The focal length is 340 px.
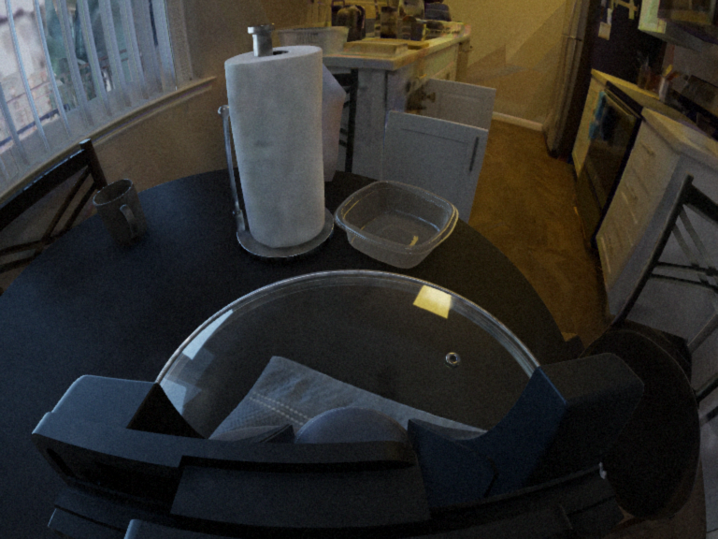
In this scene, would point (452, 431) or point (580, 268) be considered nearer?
point (452, 431)

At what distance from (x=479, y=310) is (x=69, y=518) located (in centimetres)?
22.9

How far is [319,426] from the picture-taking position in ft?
0.424

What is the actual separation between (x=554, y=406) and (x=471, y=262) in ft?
1.638

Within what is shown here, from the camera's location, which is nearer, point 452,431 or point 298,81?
point 452,431

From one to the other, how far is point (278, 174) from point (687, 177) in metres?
0.894

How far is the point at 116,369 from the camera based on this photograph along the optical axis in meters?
0.368

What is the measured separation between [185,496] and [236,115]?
1.444 feet

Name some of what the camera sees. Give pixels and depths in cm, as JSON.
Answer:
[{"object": "white paper towel roll", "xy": [276, 148], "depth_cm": 40.6}, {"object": "chair", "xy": [650, 468], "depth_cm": 46.2}, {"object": "clear plastic container", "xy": [397, 222], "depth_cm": 59.6}, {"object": "grey mug", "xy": [122, 228], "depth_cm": 52.1}, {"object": "paper towel holder", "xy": [278, 258], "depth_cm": 50.7}]

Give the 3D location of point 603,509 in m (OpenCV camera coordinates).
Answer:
(0.033, 0.032, 0.030)

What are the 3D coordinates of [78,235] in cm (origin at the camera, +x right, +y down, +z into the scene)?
(-63.0, -7.7, 59.1)

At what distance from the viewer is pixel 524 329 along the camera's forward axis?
1.385ft

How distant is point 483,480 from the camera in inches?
2.59

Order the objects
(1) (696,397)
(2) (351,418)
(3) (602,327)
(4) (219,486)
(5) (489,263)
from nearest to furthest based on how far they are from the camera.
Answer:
(4) (219,486) → (2) (351,418) → (5) (489,263) → (1) (696,397) → (3) (602,327)

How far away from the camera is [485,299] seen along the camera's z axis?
0.463 m

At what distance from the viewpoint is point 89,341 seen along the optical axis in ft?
1.299

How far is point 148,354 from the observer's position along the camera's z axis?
0.389m

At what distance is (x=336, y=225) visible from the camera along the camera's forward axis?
0.589 m
